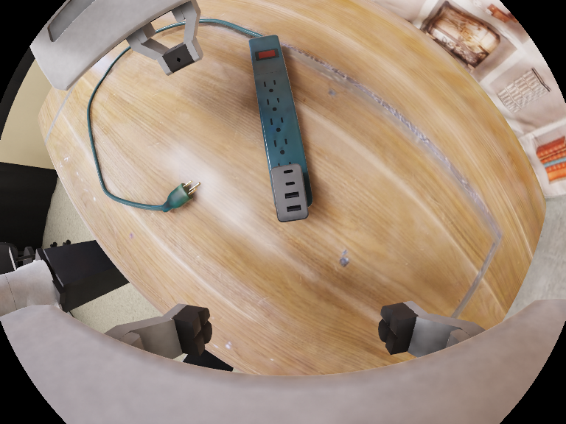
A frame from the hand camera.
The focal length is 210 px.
i need the depth for the spot at pixel (x=396, y=207)
Answer:
26.3 centimetres or so.
Let me check the distance from the spot at pixel (x=502, y=140) to the spot at pixel (x=192, y=235).
Answer:
~62.5 centimetres
What's the distance from my viewpoint to the spot at pixel (x=166, y=168)?
Answer:
Somewhere near 27.4 centimetres.
Report the depth value at the spot at pixel (x=468, y=240).
Answer:
It's about 25.9 centimetres away.
I'd like the distance from the camera to the spot at pixel (x=465, y=268).
Answer:
Close to 26.0 centimetres.
